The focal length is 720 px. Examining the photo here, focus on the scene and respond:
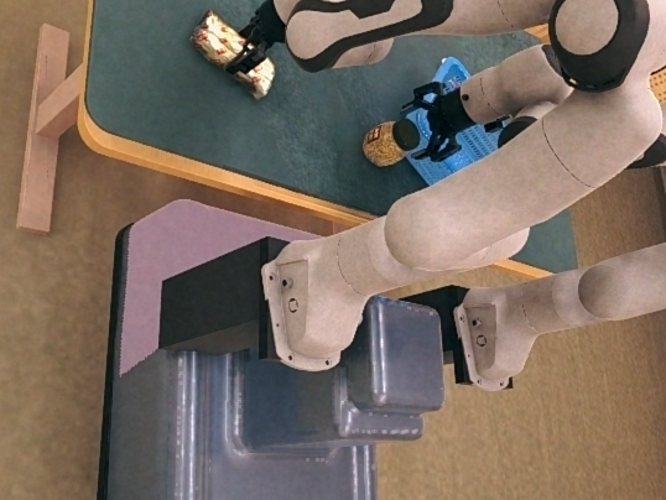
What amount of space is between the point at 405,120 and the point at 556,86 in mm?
323

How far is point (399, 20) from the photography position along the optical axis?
0.906m

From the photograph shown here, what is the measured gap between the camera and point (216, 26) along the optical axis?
122.2 centimetres

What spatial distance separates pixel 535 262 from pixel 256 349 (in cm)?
74.9

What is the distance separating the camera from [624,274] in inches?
48.29

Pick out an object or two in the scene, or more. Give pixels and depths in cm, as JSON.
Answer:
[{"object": "seed jar", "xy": [383, 145], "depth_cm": 141.1}]

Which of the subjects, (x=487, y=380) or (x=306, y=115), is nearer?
(x=306, y=115)

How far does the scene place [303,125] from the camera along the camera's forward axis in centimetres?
135.2

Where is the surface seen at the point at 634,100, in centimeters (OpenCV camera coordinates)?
(33.2, -16.5, 79.1)

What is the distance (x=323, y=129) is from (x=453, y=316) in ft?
1.562

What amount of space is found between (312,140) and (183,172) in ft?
0.987

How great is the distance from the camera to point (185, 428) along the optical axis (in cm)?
140.6

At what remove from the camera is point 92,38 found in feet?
3.549

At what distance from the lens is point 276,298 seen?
1.169m

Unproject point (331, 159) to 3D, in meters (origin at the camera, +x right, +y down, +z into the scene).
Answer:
(-0.004, -0.175, 1.381)

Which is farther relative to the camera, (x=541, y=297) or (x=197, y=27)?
(x=541, y=297)

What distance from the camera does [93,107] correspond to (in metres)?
1.054
